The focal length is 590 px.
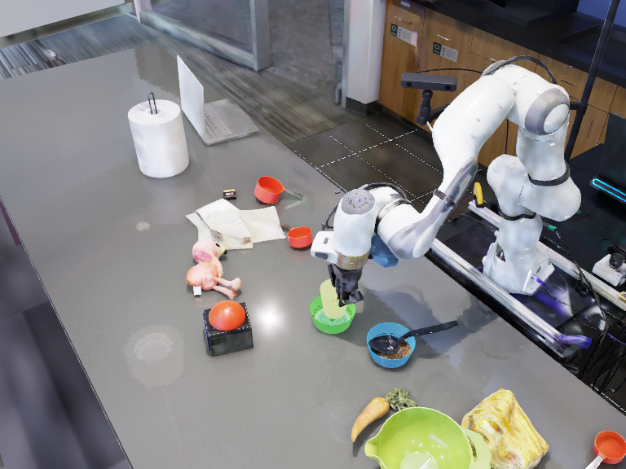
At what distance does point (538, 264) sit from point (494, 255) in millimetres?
129

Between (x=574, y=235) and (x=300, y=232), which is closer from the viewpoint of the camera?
(x=300, y=232)

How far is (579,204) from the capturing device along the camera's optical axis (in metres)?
1.49

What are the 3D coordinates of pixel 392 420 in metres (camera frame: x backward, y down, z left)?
(-1.248, 0.391, -0.167)

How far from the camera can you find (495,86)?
122.0cm

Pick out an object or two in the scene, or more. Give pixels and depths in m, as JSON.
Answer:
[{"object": "spoon", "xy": [376, 344], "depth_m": 1.473}, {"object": "paper towel roll", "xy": [151, 130], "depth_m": 1.959}, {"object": "laptop", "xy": [210, 117], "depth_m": 2.385}, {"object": "blue round bowl", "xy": [390, 330], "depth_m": 1.505}, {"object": "orange carrot", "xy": [379, 406], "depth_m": 1.313}, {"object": "cream sheet", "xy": [215, 213], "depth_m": 1.903}]

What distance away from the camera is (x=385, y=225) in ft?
4.15

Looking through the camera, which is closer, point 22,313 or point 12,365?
point 12,365

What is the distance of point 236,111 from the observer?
2.43m

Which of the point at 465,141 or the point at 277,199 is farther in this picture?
the point at 277,199

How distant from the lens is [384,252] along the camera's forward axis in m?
1.37

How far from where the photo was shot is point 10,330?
274.3cm

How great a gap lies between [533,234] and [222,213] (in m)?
0.93

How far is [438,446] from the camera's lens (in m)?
1.26

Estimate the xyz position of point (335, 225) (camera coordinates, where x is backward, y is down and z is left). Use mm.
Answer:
(-1272, -18, -48)

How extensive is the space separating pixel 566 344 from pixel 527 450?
0.43 meters

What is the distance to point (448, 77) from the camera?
1.85 metres

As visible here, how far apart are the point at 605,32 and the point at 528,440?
1.35 meters
